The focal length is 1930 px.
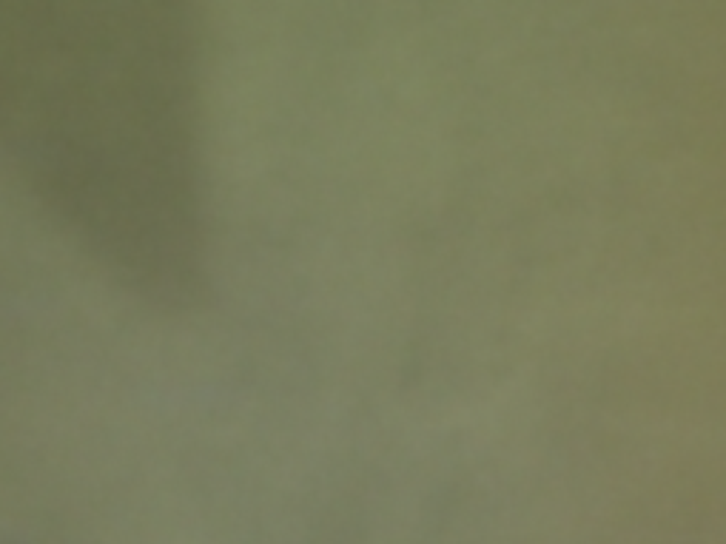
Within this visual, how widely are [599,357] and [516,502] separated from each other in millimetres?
21

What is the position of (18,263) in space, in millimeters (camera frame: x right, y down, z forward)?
(-44, -1, 247)

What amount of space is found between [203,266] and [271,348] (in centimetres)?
1.4

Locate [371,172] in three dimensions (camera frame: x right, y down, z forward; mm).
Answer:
(1, -13, 248)

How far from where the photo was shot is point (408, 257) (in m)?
0.248

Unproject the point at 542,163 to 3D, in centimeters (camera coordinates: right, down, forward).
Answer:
(2.3, -1.4, 24.9)

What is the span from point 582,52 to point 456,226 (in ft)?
0.090

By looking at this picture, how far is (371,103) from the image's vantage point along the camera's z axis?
0.816ft

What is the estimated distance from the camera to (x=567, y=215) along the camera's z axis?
9.80 inches

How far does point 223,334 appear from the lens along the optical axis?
0.812 feet

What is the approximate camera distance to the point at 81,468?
24.6 centimetres

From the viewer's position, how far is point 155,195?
0.248m

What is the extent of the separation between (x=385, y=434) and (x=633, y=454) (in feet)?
0.103

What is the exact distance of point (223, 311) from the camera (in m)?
0.247

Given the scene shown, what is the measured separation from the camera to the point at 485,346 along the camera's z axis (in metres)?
0.248

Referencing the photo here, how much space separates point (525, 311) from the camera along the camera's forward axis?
24.8 cm

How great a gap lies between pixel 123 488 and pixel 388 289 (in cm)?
4.3
